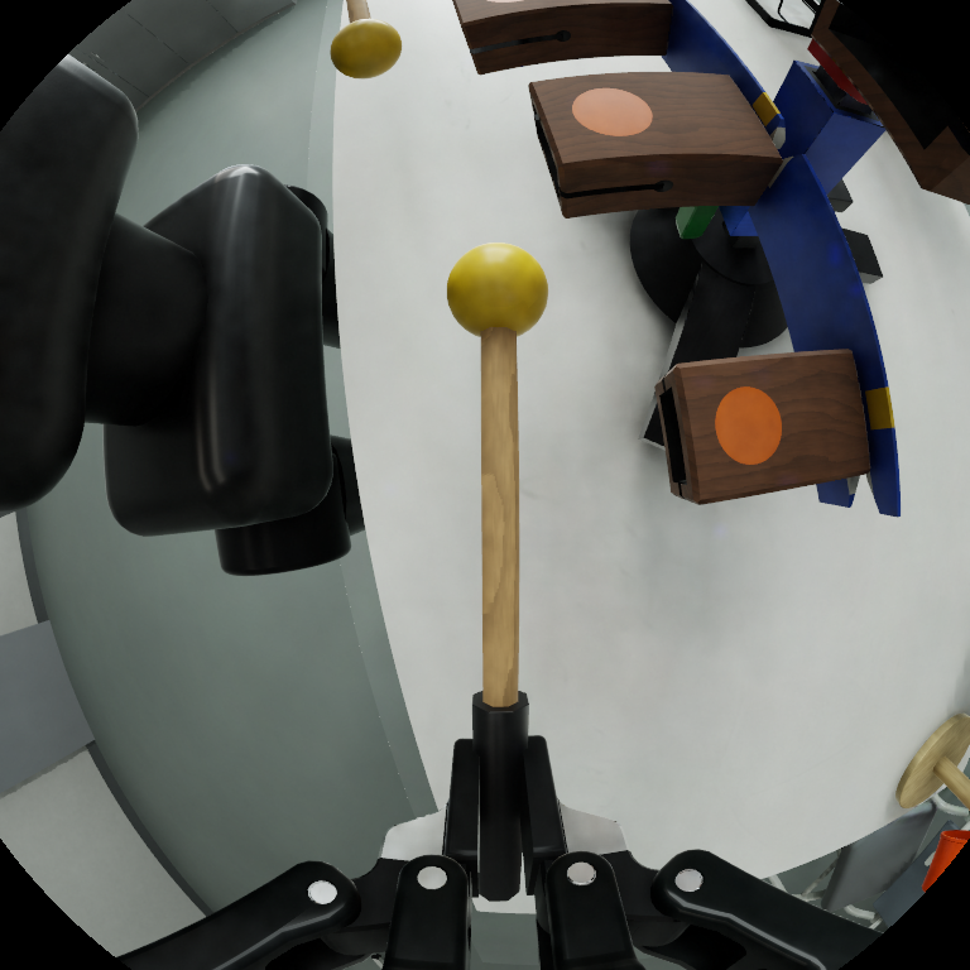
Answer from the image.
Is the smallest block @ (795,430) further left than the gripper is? no
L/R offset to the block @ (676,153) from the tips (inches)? Roughly 2.1 in right.
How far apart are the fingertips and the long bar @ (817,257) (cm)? 17.2 cm.
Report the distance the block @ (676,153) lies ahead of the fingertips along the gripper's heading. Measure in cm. About 1.7 cm along the axis.
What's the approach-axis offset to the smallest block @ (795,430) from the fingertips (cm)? That'd be 0.7 cm.
